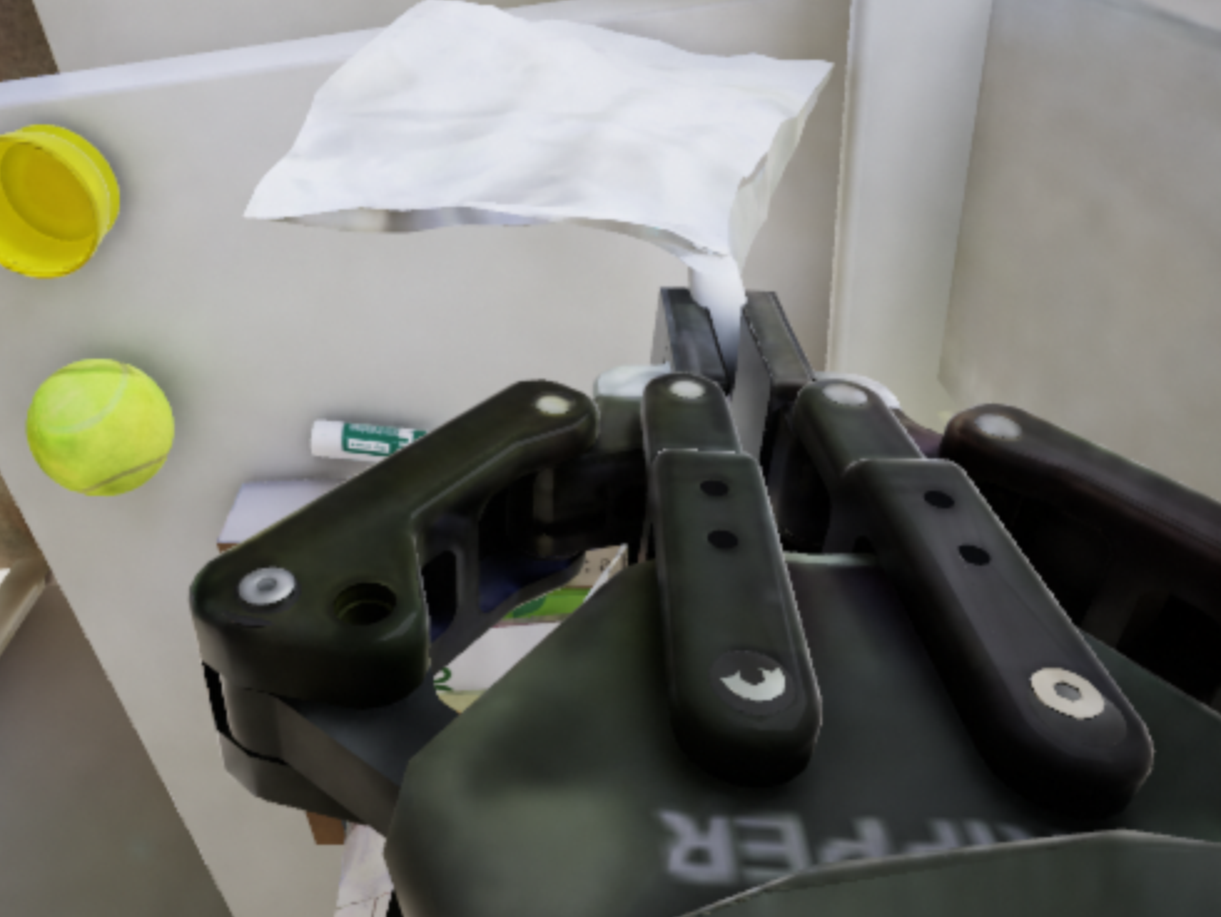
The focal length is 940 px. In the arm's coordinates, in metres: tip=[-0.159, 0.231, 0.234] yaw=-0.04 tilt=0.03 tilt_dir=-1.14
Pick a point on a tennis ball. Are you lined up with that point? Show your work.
Tennis ball: pixel (115, 449)
Going straight down, the gripper lands at: (617, 63)
Offset right in the picture ≈ -0.212 m
Offset up in the picture ≈ -0.158 m
Picture right, in the arm's axes = (cos(yaw), sin(yaw)) = (cos(-0.04), sin(-0.04)) = (0.999, -0.040)
Picture up, in the arm's axes = (-sin(yaw), cos(yaw)) = (0.040, 0.999)
Move = offset right × picture right + offset up × picture up = -0.212 × (0.999, -0.040) + (-0.158) × (0.040, 0.999) = (-0.218, -0.149) m
Goal = tip + move = (-0.159, 0.231) + (-0.218, -0.149) = (-0.377, 0.082) m
Length of the move = √((-0.218)² + (-0.149)²) = 0.264 m
Lined up (within 0.02 m)? 0.264 ≥ 0.02, so no
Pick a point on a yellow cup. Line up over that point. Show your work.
Yellow cup: pixel (33, 183)
Going straight down, the gripper lands at: (617, 63)
Offset right in the picture ≈ -0.247 m
Offset up in the picture ≈ -0.056 m
Picture right, in the arm's axes = (cos(yaw), sin(yaw)) = (cos(-0.04), sin(-0.04)) = (0.999, -0.040)
Picture up, in the arm's axes = (-sin(yaw), cos(yaw)) = (0.040, 0.999)
Move = offset right × picture right + offset up × picture up = -0.247 × (0.999, -0.040) + (-0.056) × (0.040, 0.999) = (-0.249, -0.046) m
Goal = tip + move = (-0.159, 0.231) + (-0.249, -0.046) = (-0.408, 0.185) m
Length of the move = √((-0.249)² + (-0.046)²) = 0.253 m
Already lined up (within 0.02 m)? 0.253 ≥ 0.02, so no
